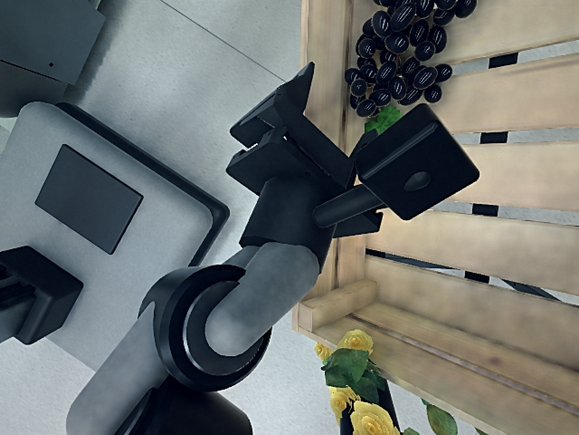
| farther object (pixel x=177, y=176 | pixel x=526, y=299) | Pixel x=177, y=176. |
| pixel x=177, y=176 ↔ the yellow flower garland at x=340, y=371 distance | 0.601 metres. |
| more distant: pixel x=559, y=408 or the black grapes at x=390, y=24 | The black grapes at x=390, y=24. |
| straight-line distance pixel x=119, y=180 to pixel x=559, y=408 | 0.715 metres. |
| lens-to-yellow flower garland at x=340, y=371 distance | 0.280 metres. |
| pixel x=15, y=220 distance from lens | 0.685 metres. |
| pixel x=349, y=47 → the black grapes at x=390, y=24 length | 0.061 metres. |
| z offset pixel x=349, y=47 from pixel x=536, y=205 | 0.060 metres. |
